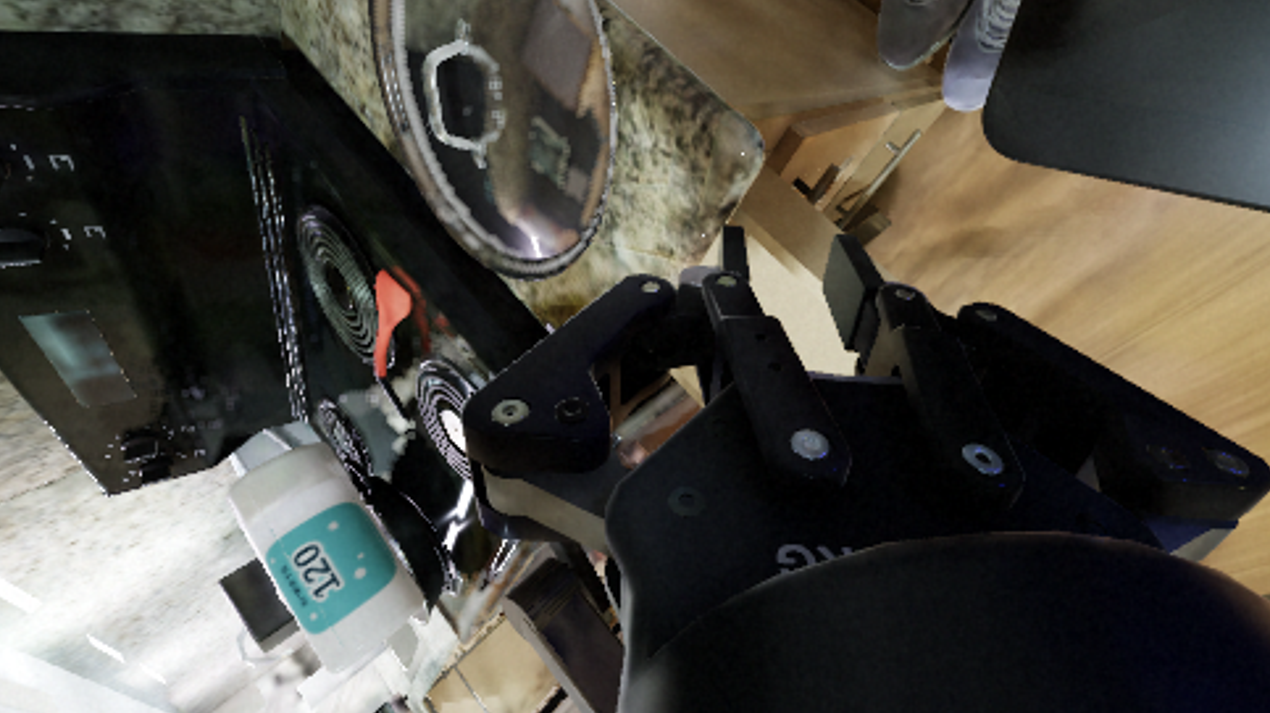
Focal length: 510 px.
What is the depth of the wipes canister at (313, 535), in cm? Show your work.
Physical size ≈ 27.2 cm
Opposite edges: (266, 460), (381, 642)
Apparent size = √((381 − 266)² + (642 − 460)²) = 215 px
Distance = focal length × physical size ÷ apparent size = 510 × 27.2 ÷ 215 = 64.5 cm
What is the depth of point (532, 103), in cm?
37.1
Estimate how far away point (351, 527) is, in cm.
67.1
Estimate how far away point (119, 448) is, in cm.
77.2
